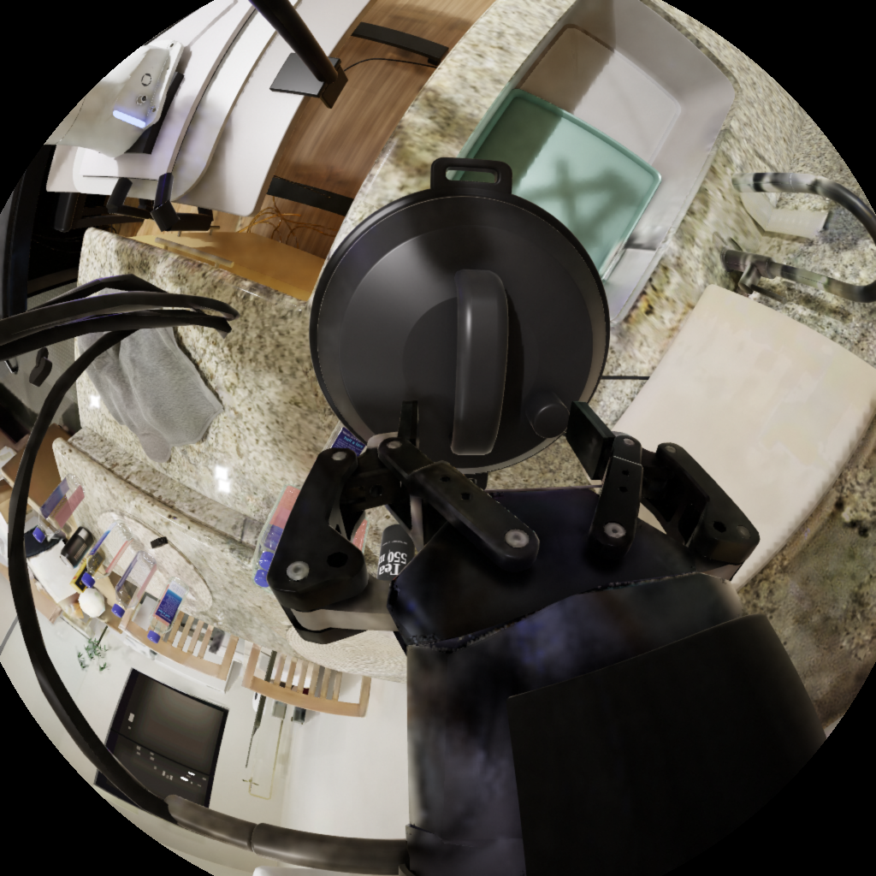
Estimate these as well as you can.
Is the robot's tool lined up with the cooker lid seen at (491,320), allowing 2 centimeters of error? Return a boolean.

false

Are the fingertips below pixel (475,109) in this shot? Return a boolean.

True.

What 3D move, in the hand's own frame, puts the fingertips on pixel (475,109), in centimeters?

Using the gripper's own axes, the move from the fingertips to pixel (475,109) is 3.1 centimeters to the right, 30.0 centimeters up and 33.2 centimeters forward.

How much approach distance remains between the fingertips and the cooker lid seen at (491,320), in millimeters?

Estimated 38 millimeters.

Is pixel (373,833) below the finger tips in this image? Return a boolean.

True.

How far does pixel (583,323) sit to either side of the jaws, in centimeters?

I'd say 8.5 centimeters to the right.

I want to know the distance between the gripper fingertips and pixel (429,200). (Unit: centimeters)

About 16.8 centimeters from pixel (429,200).

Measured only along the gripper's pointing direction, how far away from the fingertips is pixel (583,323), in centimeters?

It's 8.9 centimeters.

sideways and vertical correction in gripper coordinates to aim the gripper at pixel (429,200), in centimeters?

It's 3.1 centimeters to the left and 11.8 centimeters up.

